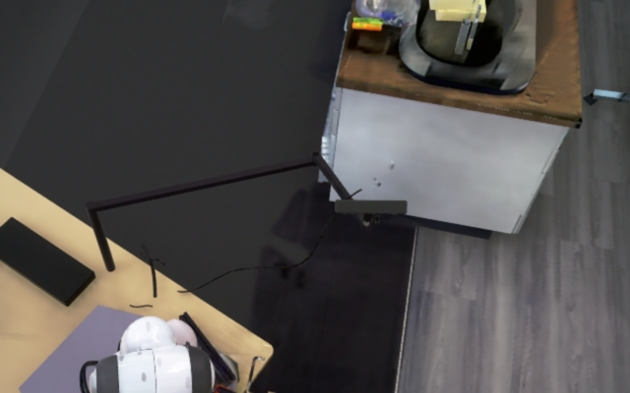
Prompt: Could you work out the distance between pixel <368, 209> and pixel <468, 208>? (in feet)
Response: 4.2ft

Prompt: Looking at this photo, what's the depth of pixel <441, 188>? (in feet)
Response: 9.8ft

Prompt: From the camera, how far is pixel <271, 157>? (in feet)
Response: 11.3ft

